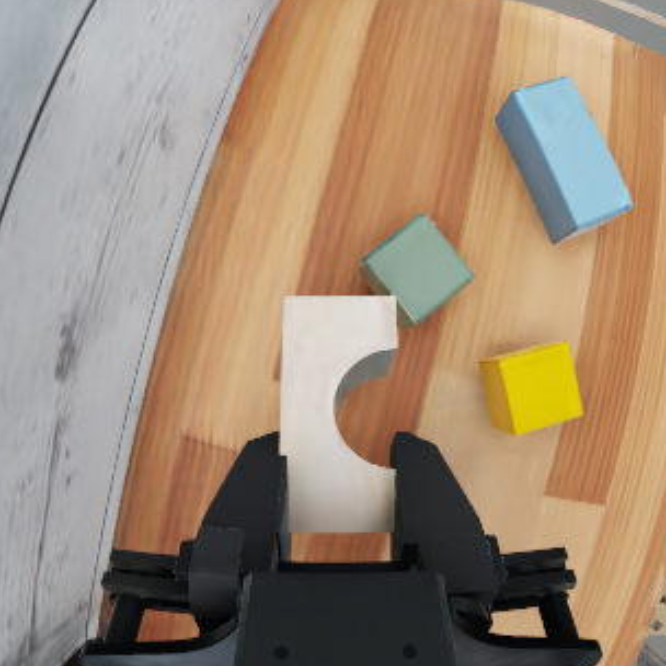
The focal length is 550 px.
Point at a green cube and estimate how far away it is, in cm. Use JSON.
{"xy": [437, 270], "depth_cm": 18.9}
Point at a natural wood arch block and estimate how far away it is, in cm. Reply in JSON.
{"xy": [342, 496], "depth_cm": 12.3}
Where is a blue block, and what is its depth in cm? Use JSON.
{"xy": [586, 176], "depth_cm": 19.3}
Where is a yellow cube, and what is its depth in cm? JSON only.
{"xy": [515, 391], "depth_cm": 18.2}
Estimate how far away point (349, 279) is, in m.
0.218
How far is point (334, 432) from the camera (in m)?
0.130
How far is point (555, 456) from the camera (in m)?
0.207
